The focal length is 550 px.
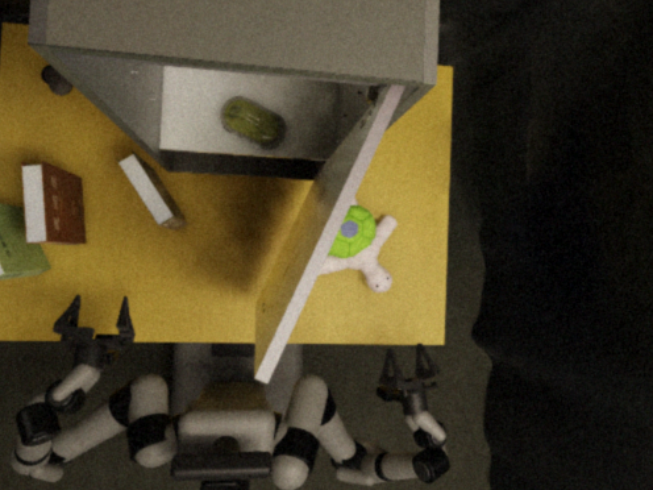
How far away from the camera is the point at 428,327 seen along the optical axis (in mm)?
1546

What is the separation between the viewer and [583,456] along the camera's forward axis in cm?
161.1

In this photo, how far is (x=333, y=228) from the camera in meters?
0.59

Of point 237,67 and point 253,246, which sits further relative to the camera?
point 253,246

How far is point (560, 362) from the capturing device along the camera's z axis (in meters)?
1.72

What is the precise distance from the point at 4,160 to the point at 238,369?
3.408 feet

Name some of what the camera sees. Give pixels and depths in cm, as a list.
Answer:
- green scrubber (262, 127): 111.3 cm
- green book (0, 261): 116.2 cm
- grey cabinet (142, 45): 53.6 cm
- brown book (57, 219): 123.6 cm

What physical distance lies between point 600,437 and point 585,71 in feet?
3.45

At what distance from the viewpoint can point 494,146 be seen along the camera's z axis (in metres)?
2.10

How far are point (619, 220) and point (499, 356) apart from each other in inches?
35.17

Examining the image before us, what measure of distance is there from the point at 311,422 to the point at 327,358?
1.07 meters

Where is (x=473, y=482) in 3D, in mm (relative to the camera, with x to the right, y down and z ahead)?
(629, 1015, 2342)

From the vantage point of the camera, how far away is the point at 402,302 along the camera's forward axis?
1.54 m

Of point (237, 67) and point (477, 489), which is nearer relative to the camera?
point (237, 67)

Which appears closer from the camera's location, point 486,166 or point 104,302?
point 104,302

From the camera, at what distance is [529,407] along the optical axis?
1931 millimetres

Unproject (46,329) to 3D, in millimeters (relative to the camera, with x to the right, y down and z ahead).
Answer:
(-705, 214, 1420)

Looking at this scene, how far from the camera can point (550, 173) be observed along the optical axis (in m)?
1.74
